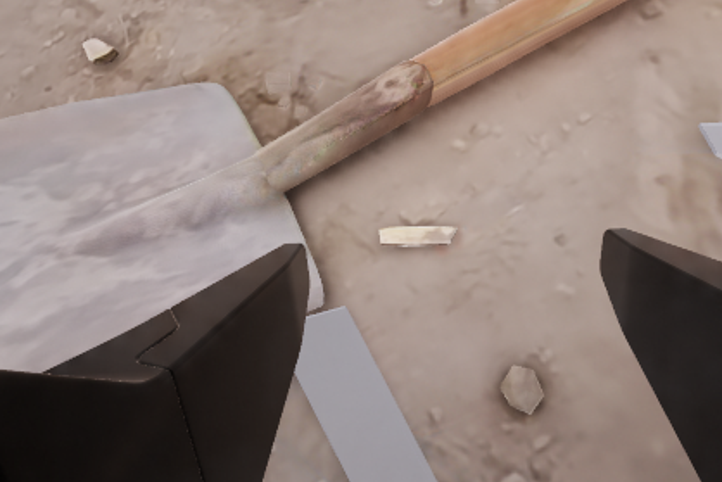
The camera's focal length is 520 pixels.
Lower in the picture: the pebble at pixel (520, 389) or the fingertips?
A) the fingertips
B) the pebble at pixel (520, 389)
B
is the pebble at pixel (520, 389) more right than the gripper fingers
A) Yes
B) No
A
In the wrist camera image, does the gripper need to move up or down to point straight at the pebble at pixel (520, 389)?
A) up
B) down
B
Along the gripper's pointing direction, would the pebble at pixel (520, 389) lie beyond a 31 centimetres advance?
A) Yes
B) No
B
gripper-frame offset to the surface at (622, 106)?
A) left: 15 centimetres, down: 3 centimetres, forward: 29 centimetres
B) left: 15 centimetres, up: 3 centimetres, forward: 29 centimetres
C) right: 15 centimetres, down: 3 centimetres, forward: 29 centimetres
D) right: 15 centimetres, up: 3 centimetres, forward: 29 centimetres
C
